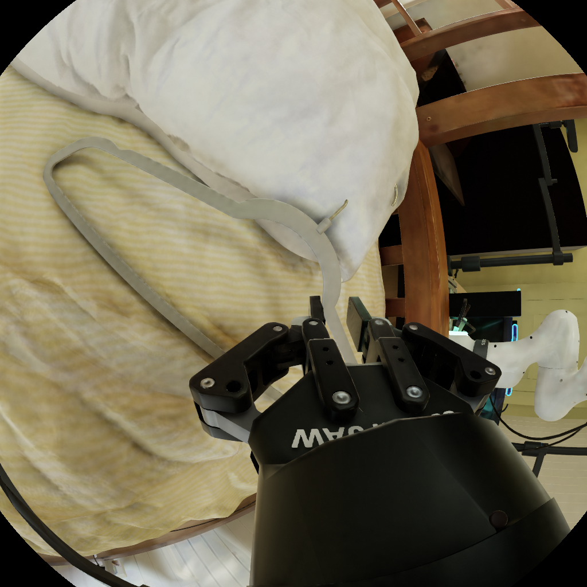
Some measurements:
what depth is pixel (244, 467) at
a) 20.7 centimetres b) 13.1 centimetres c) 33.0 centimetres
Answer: a
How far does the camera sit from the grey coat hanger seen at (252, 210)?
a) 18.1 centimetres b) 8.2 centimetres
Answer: a
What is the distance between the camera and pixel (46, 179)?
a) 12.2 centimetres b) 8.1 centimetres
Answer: a
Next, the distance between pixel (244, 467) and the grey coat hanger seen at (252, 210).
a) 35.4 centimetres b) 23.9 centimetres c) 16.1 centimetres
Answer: b
